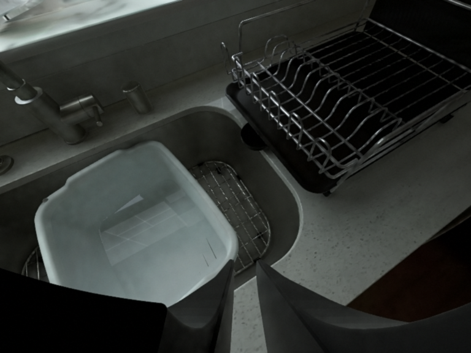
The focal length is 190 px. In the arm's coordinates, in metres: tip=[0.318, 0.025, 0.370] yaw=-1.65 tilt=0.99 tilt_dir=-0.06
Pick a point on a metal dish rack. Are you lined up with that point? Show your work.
Metal dish rack: at (462, 98)
Where the gripper would land if lowered vertically: (243, 274)
Offset right in the picture ~ 0.322 m
Offset up in the picture ~ 0.224 m
Picture right, in the arm's axes = (cos(yaw), sin(yaw)) = (cos(-1.65), sin(-1.65)) = (-0.079, -0.997)
Picture up, in the arm's axes = (-sin(yaw), cos(yaw)) = (0.997, -0.079)
Move = offset right * picture right + offset up * picture up = 0.322 * (-0.079, -0.997) + 0.224 * (0.997, -0.079) = (0.198, -0.339) m
Goal = tip + move = (0.318, 0.025) + (0.198, -0.339) = (0.516, -0.314) m
Distance to move = sqrt(0.198**2 + (-0.339)**2) = 0.393 m
Lined up (within 0.02 m)? 0.393 >= 0.02, so no
